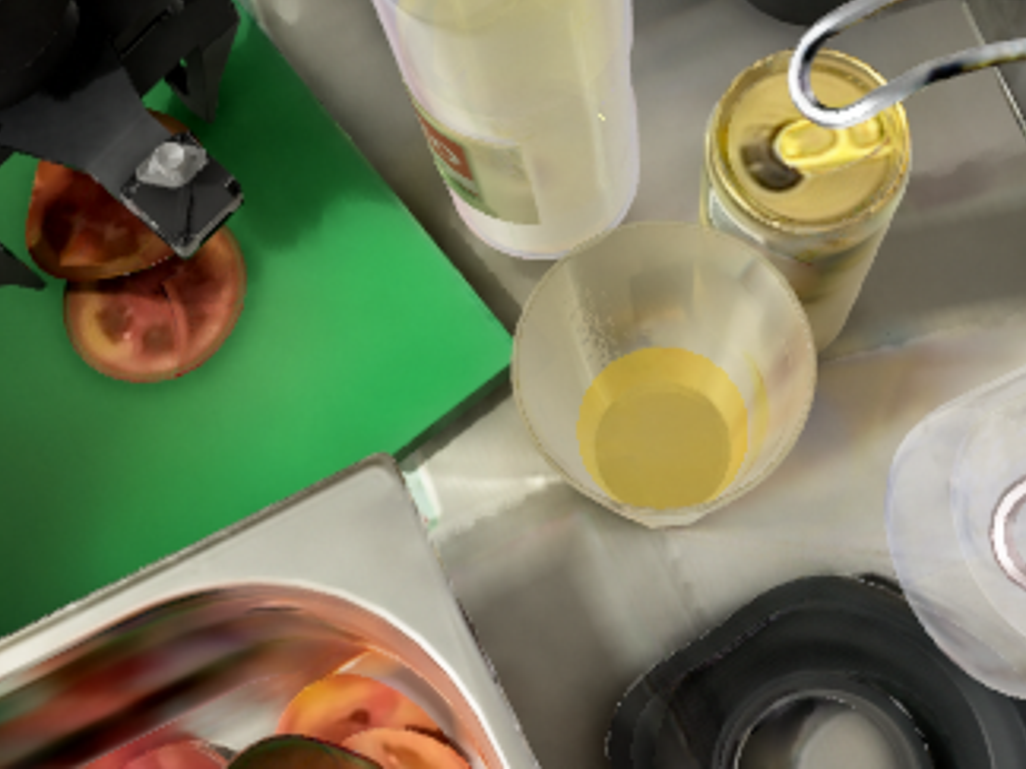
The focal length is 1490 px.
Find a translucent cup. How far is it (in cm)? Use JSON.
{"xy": [707, 406], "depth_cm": 50.1}
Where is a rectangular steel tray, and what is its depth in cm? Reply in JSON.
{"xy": [194, 678], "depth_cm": 52.0}
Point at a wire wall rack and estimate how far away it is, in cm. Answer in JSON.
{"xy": [919, 77], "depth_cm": 23.8}
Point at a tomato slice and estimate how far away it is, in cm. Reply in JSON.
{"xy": [356, 713], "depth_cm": 52.3}
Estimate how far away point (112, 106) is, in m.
0.447
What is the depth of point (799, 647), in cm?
51.3
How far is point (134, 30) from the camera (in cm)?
46.6
